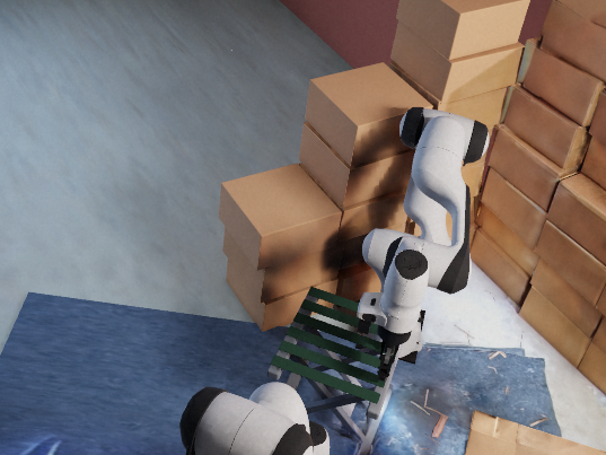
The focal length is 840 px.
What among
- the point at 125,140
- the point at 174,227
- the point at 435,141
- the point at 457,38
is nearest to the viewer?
the point at 435,141

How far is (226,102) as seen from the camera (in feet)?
10.431

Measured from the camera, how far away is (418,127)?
6.551 ft

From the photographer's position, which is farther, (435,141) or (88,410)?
(88,410)

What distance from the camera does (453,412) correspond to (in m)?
2.213

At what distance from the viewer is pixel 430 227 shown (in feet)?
6.845

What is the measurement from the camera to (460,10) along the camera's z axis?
2010mm

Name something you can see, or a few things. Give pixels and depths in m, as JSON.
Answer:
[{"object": "low stool", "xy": [309, 305], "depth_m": 2.063}, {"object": "stacked brown boxes", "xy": [502, 274], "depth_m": 2.568}]

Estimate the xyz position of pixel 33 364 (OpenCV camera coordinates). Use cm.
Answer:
(-69.8, 35.3, 218.7)

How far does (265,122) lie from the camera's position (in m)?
3.110

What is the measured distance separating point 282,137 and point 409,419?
4.115 feet

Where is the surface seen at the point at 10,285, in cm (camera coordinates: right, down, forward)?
(-83.0, 16.3, 239.4)

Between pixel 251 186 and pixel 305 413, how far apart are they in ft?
3.049

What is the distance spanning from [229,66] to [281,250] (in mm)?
1413

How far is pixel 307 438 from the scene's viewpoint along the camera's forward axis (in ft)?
4.225

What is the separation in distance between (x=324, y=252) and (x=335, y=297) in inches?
8.64

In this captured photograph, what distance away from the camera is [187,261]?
8.324ft

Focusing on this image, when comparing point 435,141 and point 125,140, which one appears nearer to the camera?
point 435,141
